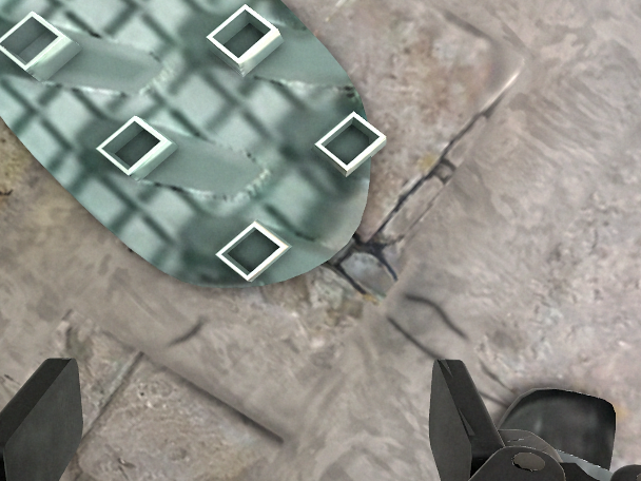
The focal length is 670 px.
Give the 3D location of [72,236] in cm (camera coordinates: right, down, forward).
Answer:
(-22.5, -0.3, 60.7)

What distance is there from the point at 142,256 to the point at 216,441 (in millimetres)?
180

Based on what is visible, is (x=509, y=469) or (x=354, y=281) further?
(x=354, y=281)

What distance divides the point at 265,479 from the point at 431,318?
21.1 cm

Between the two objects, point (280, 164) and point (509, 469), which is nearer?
point (509, 469)

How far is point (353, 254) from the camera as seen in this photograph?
23.86 inches

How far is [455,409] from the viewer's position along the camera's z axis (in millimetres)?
130

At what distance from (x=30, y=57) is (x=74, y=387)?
524 millimetres

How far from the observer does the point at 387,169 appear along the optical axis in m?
0.606

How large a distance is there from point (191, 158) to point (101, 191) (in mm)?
85

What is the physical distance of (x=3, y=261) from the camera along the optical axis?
607 millimetres

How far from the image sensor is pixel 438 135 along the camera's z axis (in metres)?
0.606

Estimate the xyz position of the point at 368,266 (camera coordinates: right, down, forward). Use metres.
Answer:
(0.044, 0.023, 0.606)

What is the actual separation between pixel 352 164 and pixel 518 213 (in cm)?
16.4

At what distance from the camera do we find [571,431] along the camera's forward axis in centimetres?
58.8

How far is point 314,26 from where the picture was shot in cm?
60.6

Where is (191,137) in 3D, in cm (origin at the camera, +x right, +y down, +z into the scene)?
(-11.4, -9.1, 59.3)

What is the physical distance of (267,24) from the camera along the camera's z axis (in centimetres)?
55.9

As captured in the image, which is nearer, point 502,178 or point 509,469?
point 509,469

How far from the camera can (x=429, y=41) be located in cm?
60.6

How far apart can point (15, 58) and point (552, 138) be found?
0.471 metres
